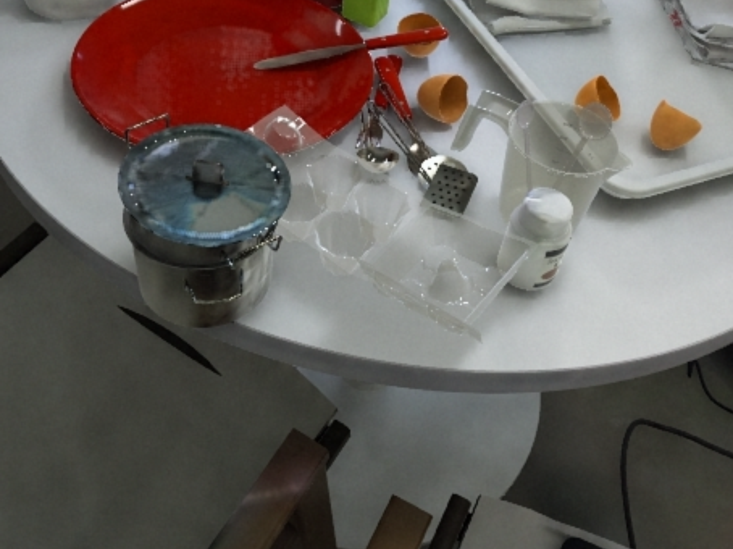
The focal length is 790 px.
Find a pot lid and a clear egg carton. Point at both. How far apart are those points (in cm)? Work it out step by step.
Pot lid: at (183, 199), depth ≈ 47.1 cm
Clear egg carton: at (341, 204), depth ≈ 57.3 cm
Difference across the image ≈ 8.6 cm
Depth difference = 57.3 − 47.1 = 10.2 cm
Total distance = √(difference across the image² + depth difference²) = √(8.6² + 10.2²) = 13.3 cm
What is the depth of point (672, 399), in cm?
139.5
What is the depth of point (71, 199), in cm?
58.3
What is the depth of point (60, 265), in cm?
90.6
